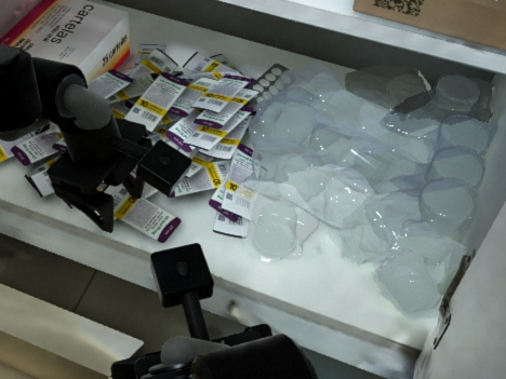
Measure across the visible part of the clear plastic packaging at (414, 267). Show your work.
True size ~ 9.1 cm
Opposite edges: (396, 308), (431, 231)
Size in the image = sqrt((431 - 396)**2 + (308 - 231)**2) = 85 px
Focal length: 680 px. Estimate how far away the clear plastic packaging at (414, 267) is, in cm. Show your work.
Distance from the camera = focal length * true size / size in the image = 680 * 9.1 / 85 = 72.8 cm
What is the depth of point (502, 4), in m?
0.50
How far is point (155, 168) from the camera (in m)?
0.66
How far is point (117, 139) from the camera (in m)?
0.69
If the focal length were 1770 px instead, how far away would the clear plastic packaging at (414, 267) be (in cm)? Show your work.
Distance from the camera = focal length * true size / size in the image = 1770 * 9.1 / 85 = 189.5 cm
